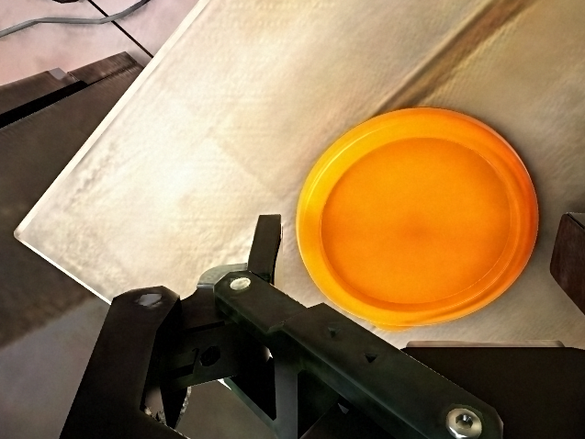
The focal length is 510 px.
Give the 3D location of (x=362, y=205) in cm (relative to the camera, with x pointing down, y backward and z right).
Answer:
(-0.5, -16.8, 2.3)

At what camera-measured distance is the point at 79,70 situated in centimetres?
81.5

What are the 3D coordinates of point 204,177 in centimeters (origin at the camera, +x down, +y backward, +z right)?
(-1.4, -16.8, -2.9)

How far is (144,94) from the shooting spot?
15.8 cm

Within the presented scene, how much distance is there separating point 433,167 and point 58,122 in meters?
0.615

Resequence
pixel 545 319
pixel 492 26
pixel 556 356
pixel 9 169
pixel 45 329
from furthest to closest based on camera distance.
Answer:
1. pixel 9 169
2. pixel 45 329
3. pixel 545 319
4. pixel 492 26
5. pixel 556 356

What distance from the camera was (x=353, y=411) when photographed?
0.271ft

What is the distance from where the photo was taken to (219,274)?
12.6cm

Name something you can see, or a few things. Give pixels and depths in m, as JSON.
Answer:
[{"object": "orange round lid", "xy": [412, 180], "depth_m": 0.164}]

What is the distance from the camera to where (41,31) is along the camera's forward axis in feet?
3.322

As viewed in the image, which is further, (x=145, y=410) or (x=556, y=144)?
(x=556, y=144)

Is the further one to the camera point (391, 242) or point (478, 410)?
point (391, 242)

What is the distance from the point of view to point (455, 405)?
0.240 ft

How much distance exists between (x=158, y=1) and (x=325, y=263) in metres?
0.953

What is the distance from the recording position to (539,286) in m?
0.182

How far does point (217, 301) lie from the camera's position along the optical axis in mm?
110

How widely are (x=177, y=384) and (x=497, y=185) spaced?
115 millimetres

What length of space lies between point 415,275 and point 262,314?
3.63 inches
